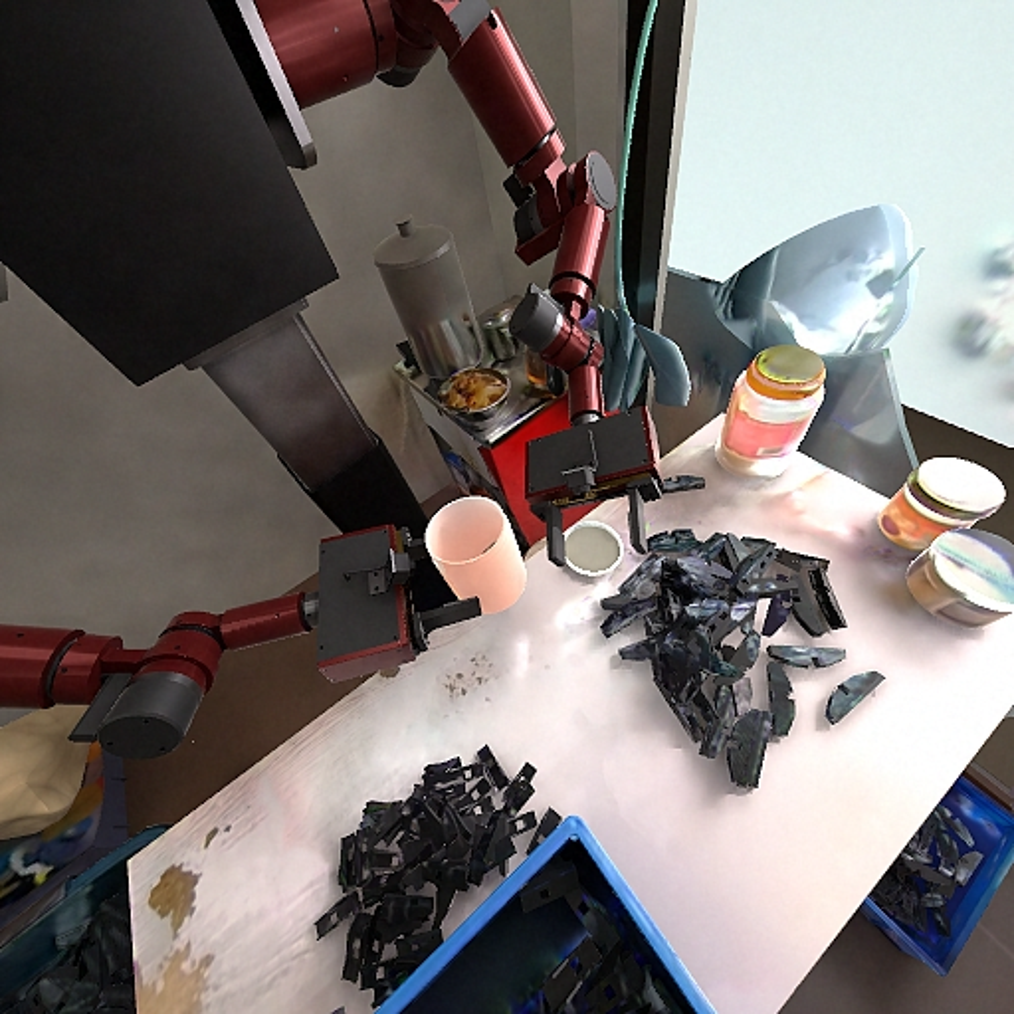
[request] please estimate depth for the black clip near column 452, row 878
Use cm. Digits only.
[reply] 38.5
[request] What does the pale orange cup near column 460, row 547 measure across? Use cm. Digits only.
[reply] 7.9
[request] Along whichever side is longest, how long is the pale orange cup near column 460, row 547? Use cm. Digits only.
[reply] 13.4
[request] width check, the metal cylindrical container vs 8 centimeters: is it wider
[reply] yes
